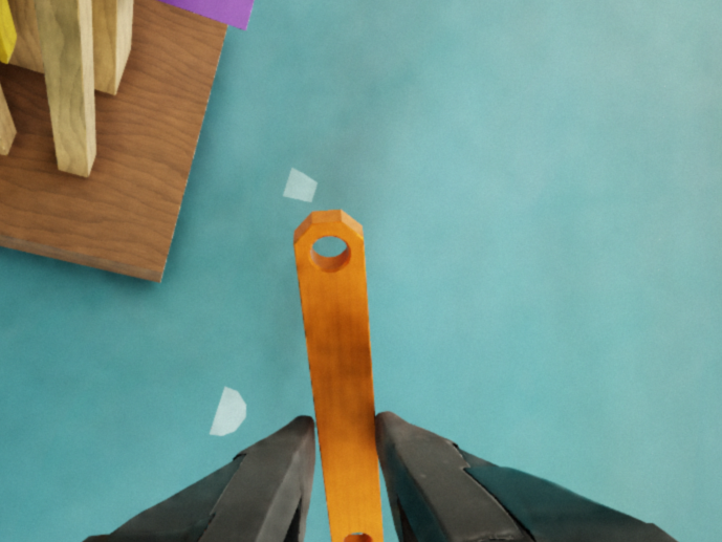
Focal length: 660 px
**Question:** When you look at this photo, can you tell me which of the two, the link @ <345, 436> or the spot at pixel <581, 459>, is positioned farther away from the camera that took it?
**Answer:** The spot at pixel <581, 459> is further.

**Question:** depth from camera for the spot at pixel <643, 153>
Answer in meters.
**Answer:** That's 0.349 m.

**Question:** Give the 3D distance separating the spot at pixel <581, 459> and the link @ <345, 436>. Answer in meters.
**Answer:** Best guess: 0.156 m.

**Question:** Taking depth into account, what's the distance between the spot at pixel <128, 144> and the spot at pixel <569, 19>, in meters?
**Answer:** About 0.253 m apart.

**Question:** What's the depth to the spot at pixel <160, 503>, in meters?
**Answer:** Roughly 0.103 m from the viewpoint.

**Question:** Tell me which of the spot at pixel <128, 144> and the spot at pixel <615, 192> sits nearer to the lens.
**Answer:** Closer: the spot at pixel <128, 144>

